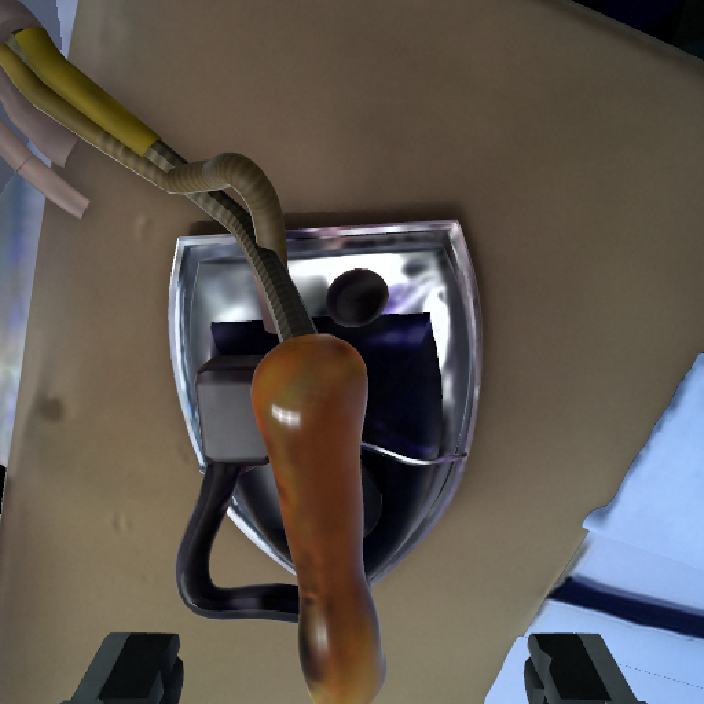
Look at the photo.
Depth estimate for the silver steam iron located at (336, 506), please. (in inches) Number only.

6.2

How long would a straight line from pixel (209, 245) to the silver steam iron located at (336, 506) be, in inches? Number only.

5.4

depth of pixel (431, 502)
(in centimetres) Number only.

26.5

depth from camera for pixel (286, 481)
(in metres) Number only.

0.150

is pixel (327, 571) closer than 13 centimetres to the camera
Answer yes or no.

no

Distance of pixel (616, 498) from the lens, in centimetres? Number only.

28.7

